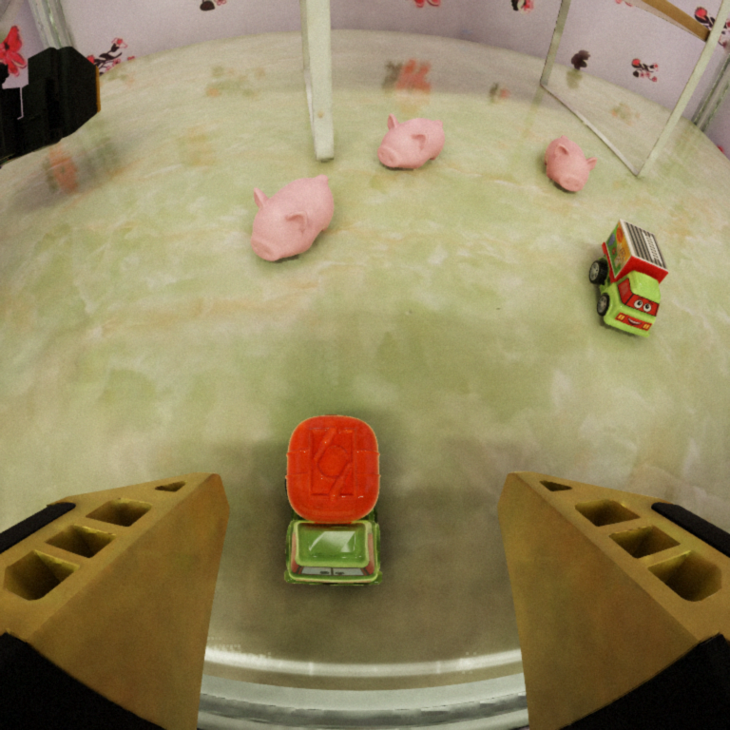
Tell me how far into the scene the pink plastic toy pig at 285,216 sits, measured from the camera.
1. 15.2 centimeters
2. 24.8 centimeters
1. 15.2 centimeters
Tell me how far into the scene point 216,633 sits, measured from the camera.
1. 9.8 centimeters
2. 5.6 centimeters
1. 9.8 centimeters
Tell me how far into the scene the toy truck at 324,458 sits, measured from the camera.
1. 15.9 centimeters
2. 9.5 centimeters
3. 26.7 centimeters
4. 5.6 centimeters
2. 9.5 centimeters
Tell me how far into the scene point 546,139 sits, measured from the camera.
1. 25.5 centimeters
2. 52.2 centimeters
1. 25.5 centimeters
